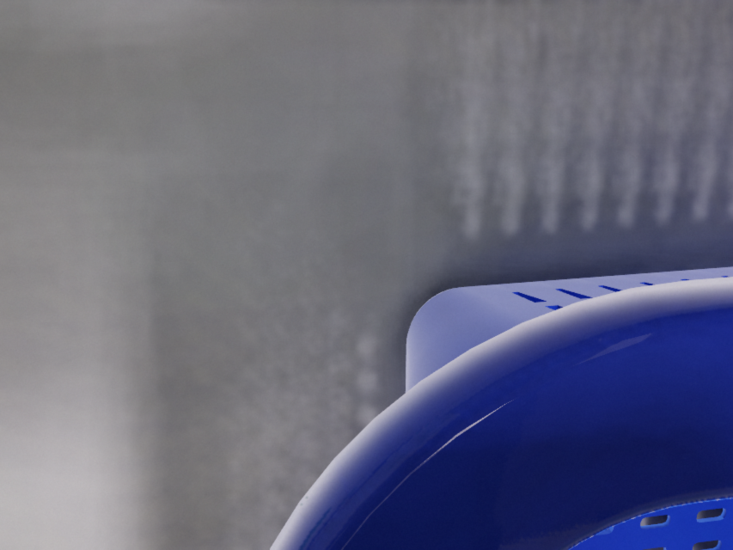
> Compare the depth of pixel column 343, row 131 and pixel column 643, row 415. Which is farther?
pixel column 343, row 131
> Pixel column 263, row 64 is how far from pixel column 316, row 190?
About 2.4 centimeters, straight-line.
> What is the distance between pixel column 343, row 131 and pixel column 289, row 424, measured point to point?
Straight line: 5.7 centimeters.
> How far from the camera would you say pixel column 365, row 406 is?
Close to 19.8 centimeters.
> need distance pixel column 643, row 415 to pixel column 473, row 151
Approximately 11.5 centimeters.
